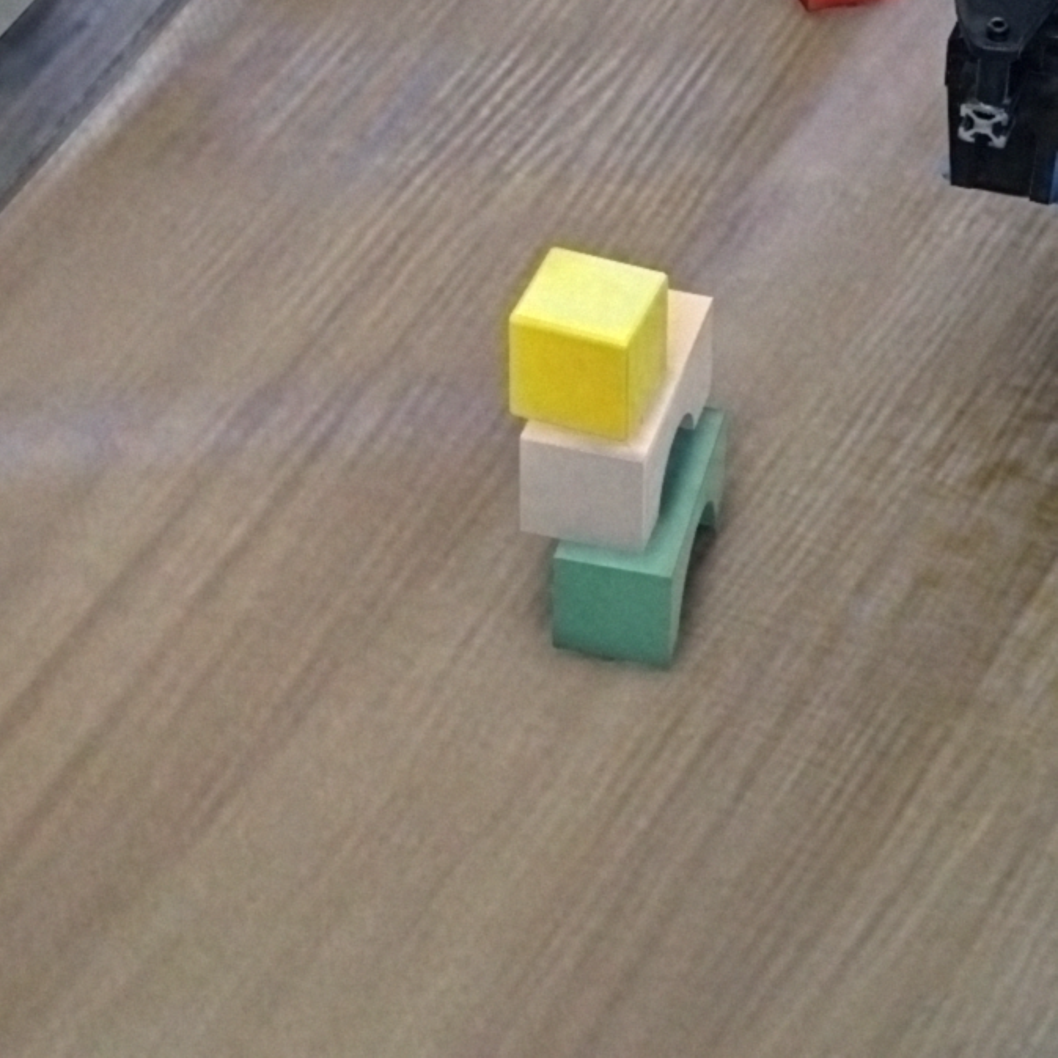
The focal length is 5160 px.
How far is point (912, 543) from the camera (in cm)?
125.6
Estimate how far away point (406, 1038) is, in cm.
114.2
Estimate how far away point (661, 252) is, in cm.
134.1
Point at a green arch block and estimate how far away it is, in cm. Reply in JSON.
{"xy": [618, 620], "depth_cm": 122.0}
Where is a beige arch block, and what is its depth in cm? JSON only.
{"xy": [562, 462], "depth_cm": 120.0}
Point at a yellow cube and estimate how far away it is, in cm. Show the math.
Location: (598, 308)
Edges: (567, 429), (608, 259)
Apparent size = √((608 − 567)² + (429 − 259)²) = 175 px
Actual size ≈ 4.0 cm
Depth = focal length × actual size / apparent size = 5160 × 4.0 / 175 = 117.9 cm
